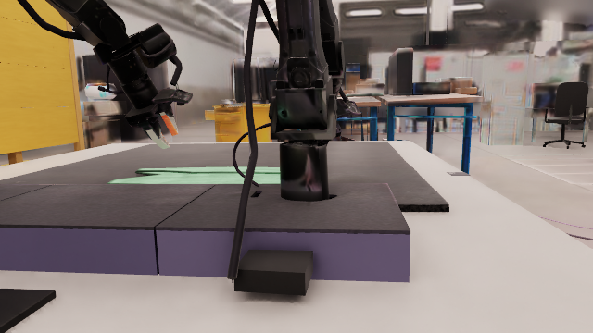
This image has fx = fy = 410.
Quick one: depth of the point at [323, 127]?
Close to 54.5 centimetres.
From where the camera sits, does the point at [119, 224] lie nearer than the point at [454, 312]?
No.
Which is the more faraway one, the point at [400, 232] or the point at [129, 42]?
The point at [129, 42] is further away.
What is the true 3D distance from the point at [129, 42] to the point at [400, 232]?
About 61.1 centimetres.
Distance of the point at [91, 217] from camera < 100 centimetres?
Yes.
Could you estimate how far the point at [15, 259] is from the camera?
45.6 centimetres, roughly.
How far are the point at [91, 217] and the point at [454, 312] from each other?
Approximately 39.6 centimetres.
